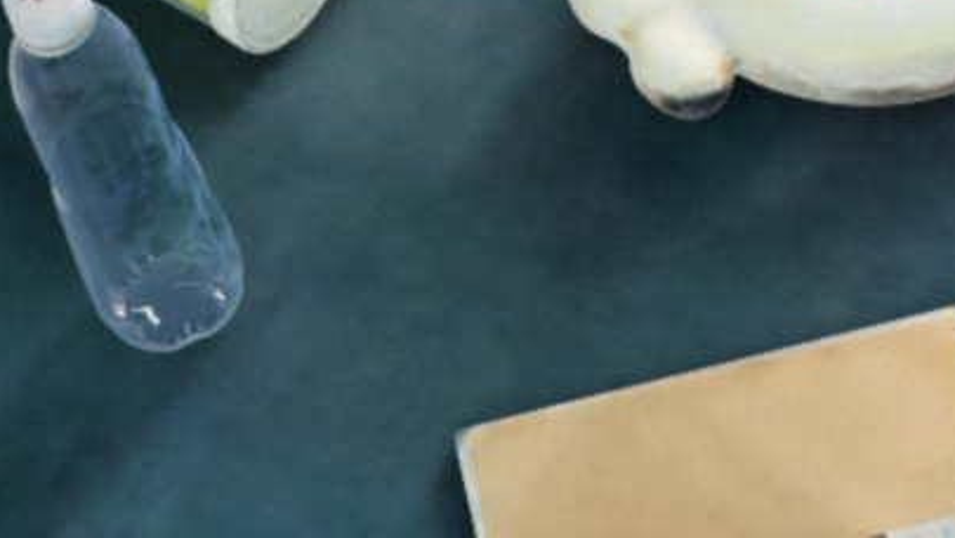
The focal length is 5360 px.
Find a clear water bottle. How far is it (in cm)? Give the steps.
Pixel: (163, 300)
Edges: (56, 209), (193, 151)
Size in pixels = sqrt((193 - 56)^2 + (209 - 151)^2) = 149 px
Real size ≈ 6.0 cm
Distance from the camera = focal length * real size / size in pixels = 5360 * 6.0 / 149 = 215.8 cm
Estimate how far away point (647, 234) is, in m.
2.20
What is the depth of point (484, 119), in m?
2.24
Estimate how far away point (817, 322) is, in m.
2.16
